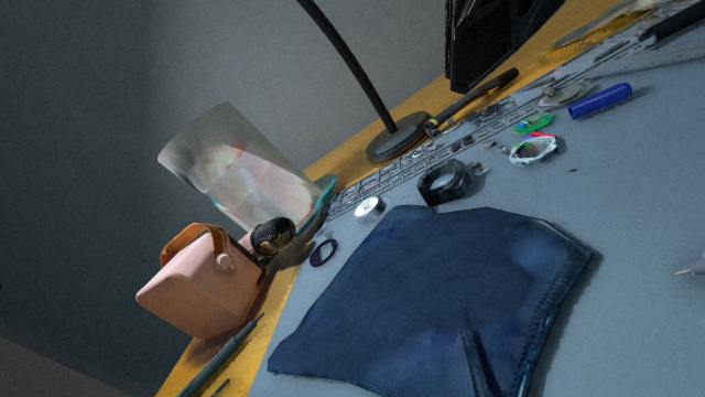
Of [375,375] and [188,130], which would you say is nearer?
[375,375]

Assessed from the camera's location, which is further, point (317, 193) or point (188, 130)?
point (317, 193)

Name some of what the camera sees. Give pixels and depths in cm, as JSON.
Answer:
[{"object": "pink microphone", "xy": [264, 238], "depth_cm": 24.2}, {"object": "black watch case", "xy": [442, 176], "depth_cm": 20.5}, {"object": "pink speaker box", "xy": [212, 300], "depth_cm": 20.8}, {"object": "large tapered container", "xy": [232, 160], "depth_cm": 28.0}, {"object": "desk lamp", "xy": [397, 139], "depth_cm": 30.7}, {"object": "dark navy cloth", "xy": [433, 325], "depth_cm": 11.1}]

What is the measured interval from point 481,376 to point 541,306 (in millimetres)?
36

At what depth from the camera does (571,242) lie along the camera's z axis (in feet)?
0.339

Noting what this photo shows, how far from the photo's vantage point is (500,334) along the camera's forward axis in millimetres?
93

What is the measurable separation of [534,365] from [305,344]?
0.400 feet

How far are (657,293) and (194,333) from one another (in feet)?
1.081

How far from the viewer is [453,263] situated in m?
0.131

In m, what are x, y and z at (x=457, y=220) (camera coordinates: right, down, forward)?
(0.069, 0.014, 0.154)

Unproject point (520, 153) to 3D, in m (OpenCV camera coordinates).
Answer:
(0.124, -0.033, 0.173)

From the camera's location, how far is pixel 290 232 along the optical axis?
245 millimetres

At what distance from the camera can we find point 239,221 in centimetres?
31.5

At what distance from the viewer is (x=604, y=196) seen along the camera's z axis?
0.372 ft

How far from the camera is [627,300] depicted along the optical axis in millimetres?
82

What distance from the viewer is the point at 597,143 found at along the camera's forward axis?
0.455 feet

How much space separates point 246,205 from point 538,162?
0.294 metres

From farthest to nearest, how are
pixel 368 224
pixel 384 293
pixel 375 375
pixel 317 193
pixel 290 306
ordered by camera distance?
pixel 317 193 → pixel 368 224 → pixel 290 306 → pixel 384 293 → pixel 375 375
